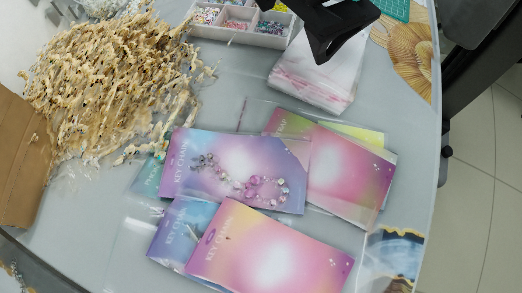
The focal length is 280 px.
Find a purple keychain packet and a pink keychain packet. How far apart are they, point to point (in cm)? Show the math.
Purple keychain packet: pixel (249, 166), depth ≈ 28.7 cm
Pink keychain packet: pixel (228, 246), depth ≈ 26.2 cm
Offset in the image plane ≈ 8.0 cm
Depth offset = 28.7 - 26.2 = 2.5 cm
Distance = sqrt(offset in the image plane^2 + depth offset^2) = sqrt(8.0^2 + 2.5^2) = 8.4 cm
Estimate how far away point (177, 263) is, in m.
0.267
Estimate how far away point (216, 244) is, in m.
0.262
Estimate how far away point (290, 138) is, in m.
0.289
